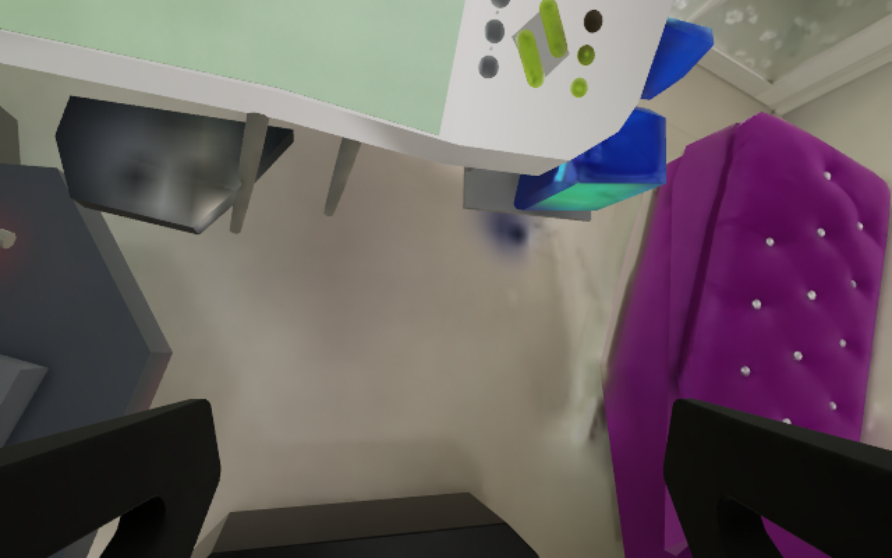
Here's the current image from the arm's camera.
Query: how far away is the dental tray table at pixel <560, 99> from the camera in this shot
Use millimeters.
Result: Roughly 303 mm
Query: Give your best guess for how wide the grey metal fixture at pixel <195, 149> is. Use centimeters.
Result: Roughly 7.3 cm
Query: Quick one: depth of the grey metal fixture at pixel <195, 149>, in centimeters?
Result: Roughly 31.4 cm
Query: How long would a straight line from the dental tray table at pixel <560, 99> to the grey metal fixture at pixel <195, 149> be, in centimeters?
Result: Roughly 23.2 cm
